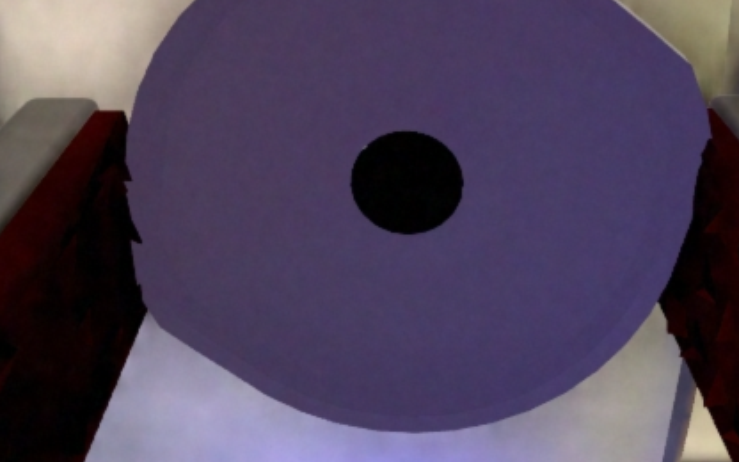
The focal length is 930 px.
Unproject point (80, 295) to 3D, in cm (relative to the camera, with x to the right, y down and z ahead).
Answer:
(-1.8, 0.4, 5.9)

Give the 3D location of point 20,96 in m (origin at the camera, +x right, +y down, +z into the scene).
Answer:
(-0.033, -0.013, 0.089)

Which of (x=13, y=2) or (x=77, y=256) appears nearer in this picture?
(x=77, y=256)

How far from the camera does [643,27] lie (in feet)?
0.197

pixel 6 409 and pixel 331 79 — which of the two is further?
pixel 331 79

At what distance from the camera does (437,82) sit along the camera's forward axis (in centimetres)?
6.8

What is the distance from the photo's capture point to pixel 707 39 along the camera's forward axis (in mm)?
84

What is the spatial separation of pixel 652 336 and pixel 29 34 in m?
0.070

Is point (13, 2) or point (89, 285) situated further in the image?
point (13, 2)

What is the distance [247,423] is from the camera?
0.351ft

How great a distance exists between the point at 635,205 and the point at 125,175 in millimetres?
37

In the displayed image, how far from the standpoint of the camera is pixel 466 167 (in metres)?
0.070

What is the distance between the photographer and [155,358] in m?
0.103

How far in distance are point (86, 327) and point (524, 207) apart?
33 millimetres

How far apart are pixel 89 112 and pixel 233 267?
16 mm

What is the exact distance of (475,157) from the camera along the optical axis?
0.070 metres

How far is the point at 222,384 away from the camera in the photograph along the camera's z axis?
0.104 metres

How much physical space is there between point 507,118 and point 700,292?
0.061 feet

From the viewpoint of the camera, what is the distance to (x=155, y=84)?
0.213 ft

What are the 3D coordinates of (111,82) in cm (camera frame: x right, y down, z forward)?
(-2.4, -1.4, 8.8)
